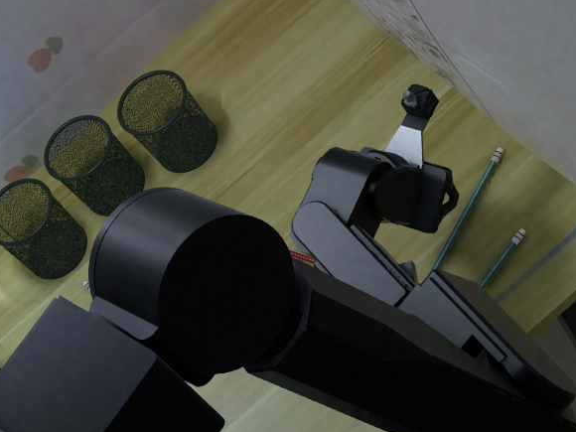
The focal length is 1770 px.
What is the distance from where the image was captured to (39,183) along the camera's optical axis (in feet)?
6.63

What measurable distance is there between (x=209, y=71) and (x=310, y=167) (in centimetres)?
21.5

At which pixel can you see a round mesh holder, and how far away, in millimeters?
[102, 194], 2103 millimeters

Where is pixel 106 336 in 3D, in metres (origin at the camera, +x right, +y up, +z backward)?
(-0.128, -0.085, -1.252)

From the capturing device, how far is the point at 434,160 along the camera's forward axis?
194.1cm

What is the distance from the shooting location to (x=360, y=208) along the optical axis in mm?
1669

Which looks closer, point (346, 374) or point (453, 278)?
point (346, 374)

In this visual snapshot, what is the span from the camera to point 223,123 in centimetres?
208.6

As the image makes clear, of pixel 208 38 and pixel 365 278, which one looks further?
pixel 208 38

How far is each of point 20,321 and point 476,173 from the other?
562 millimetres

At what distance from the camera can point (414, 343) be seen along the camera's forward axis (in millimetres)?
1402

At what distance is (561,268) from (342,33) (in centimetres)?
43.9

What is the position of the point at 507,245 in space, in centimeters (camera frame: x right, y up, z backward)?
(22.9, -3.1, -184.3)

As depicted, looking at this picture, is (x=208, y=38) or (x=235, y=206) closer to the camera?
(x=235, y=206)

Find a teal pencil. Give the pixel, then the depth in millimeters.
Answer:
(439, 264), 1866 millimeters

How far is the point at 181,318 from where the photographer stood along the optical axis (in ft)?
4.16

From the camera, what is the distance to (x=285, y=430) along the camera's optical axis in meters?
1.85

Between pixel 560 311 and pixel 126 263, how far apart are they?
2.138 feet

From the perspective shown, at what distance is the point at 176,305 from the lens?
4.141ft
